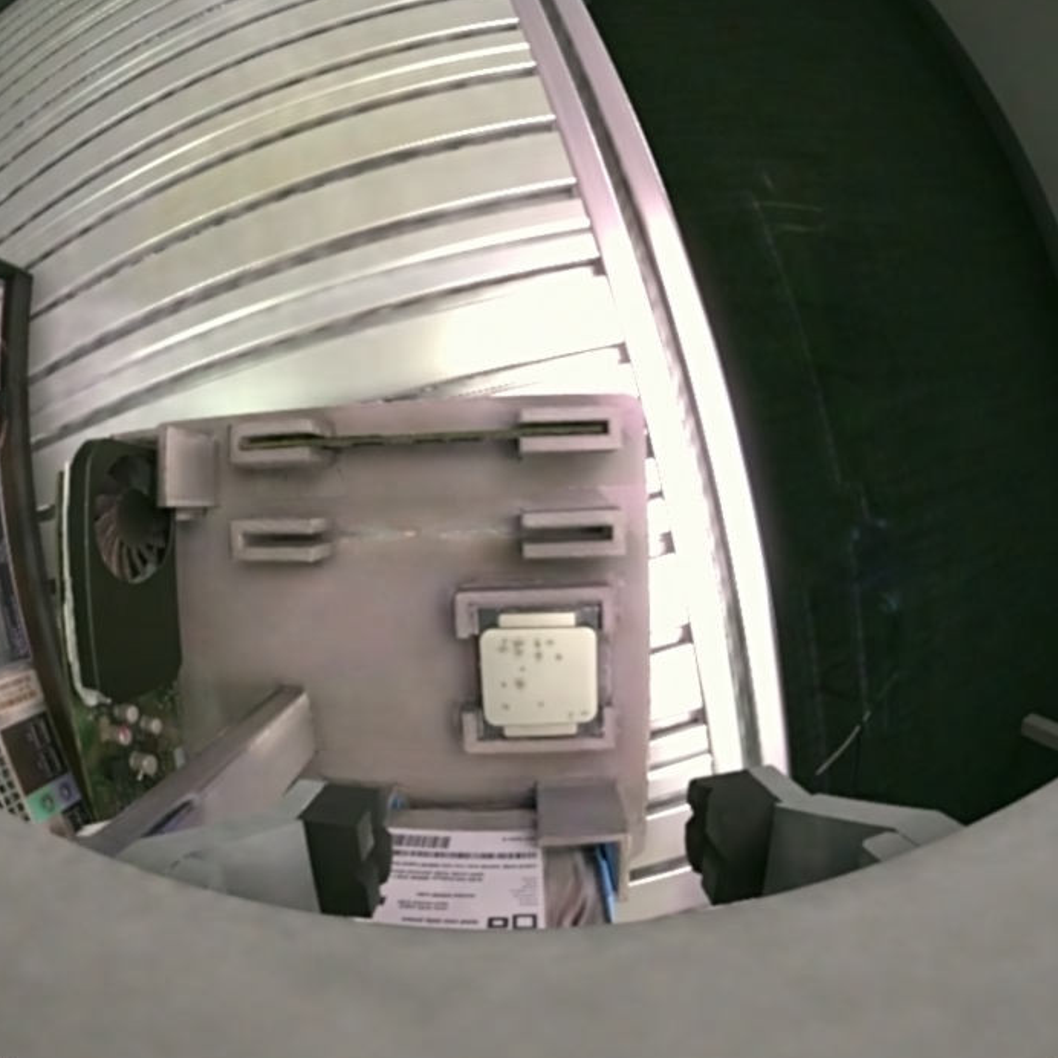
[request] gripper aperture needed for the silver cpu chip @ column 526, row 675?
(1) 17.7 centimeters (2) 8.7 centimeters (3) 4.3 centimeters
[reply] (3) 4.3 centimeters
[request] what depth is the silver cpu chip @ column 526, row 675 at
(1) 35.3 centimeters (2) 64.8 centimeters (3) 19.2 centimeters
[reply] (3) 19.2 centimeters
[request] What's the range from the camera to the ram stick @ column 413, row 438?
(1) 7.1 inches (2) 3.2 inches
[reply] (1) 7.1 inches
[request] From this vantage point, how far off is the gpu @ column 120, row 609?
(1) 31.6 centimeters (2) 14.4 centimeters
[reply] (2) 14.4 centimeters
